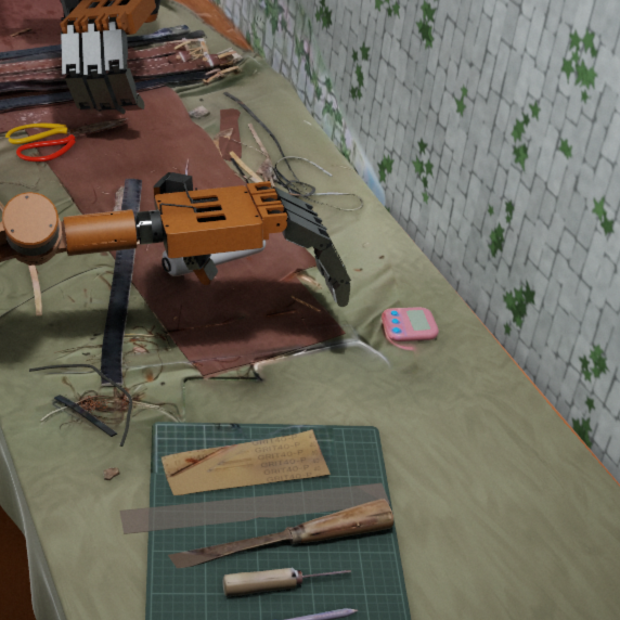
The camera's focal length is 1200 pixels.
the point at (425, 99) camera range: 1.88 m
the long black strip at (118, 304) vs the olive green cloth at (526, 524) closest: the olive green cloth
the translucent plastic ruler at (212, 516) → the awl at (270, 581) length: 0.13 m
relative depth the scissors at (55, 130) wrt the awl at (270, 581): 0.73 m
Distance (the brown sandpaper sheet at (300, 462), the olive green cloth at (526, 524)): 0.29 m
